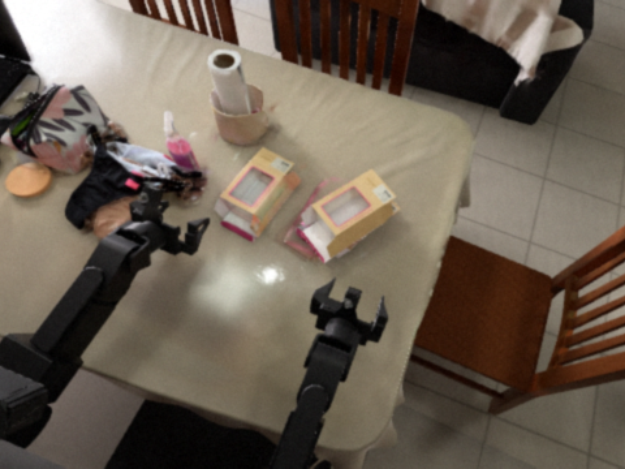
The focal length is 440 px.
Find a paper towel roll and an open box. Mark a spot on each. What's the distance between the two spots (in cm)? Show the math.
Paper towel roll: pixel (228, 81), depth ≈ 97.6 cm
Open box: pixel (244, 199), depth ≈ 99.8 cm
Offset in the image plane ≈ 26.5 cm
Depth offset = 99.8 - 97.6 = 2.2 cm
Distance = sqrt(offset in the image plane^2 + depth offset^2) = sqrt(26.5^2 + 2.2^2) = 26.6 cm
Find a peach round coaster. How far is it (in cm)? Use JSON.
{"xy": [29, 180], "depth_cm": 99.5}
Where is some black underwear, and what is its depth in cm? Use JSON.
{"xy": [115, 179], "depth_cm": 97.4}
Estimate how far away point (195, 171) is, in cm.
100.9
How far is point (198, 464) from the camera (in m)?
1.273
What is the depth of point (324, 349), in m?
0.732
